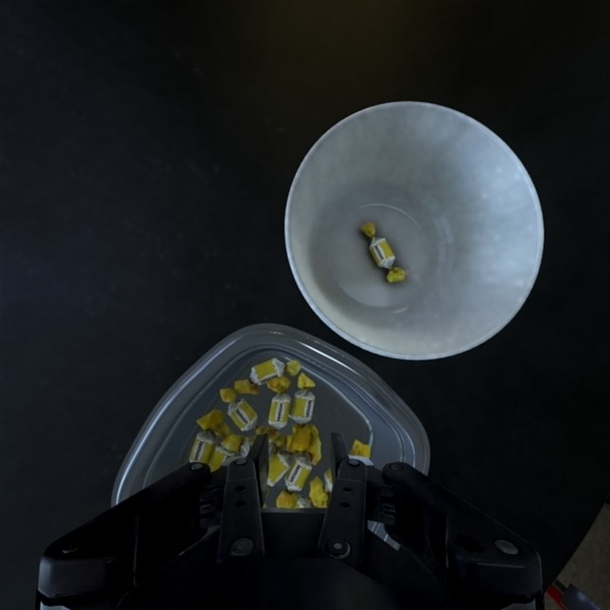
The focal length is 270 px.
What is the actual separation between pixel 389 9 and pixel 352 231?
0.755 ft

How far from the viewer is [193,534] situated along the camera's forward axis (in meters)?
0.11

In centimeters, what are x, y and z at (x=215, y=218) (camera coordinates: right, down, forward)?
(-7.7, -7.4, 23.6)

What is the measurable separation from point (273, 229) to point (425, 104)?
0.14 m

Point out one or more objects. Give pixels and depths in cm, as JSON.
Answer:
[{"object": "sweet", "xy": [240, 405], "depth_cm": 21.0}, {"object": "white bowl", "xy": [412, 199], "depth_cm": 23.5}]

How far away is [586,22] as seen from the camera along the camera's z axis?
0.28 m

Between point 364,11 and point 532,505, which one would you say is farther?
point 364,11

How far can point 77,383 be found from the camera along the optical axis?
8.54 inches

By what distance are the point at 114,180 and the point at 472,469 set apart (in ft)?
1.28

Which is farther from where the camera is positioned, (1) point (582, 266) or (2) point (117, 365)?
(1) point (582, 266)

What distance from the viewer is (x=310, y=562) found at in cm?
4.4

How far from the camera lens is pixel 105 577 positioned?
0.07 m

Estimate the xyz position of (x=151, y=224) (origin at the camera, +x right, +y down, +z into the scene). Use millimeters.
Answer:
(-130, -68, 232)

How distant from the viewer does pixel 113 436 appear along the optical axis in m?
0.21

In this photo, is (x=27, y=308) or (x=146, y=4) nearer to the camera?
(x=27, y=308)

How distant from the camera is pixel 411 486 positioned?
10.7 centimetres

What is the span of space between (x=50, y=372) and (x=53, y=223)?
121 mm

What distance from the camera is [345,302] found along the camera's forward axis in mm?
227
